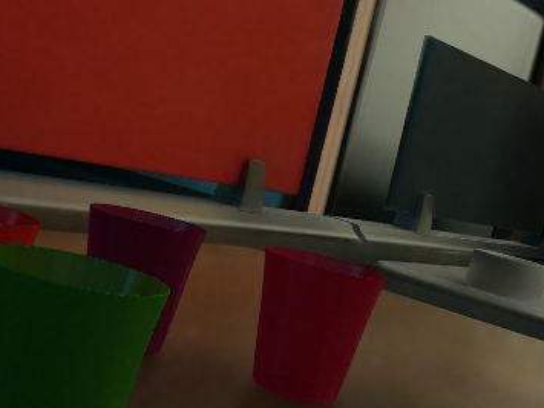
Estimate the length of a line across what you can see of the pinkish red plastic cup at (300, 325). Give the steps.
Physical size ≈ 6.3 cm
Endpoints: (259, 315), (359, 340)
Size in pixels = √((359 - 259)² + (340 - 315)²) = 103 px
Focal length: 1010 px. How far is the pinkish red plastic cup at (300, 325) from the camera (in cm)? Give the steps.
Distance = focal length × physical size / size in pixels = 1010 × 6.3 / 103 = 61.8 cm
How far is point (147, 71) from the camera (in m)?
1.230
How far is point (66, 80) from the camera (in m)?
1.134
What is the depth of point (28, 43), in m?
1.080
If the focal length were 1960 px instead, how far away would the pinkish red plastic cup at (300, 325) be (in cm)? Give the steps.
Distance = focal length × physical size / size in pixels = 1960 × 6.3 / 103 = 119.9 cm
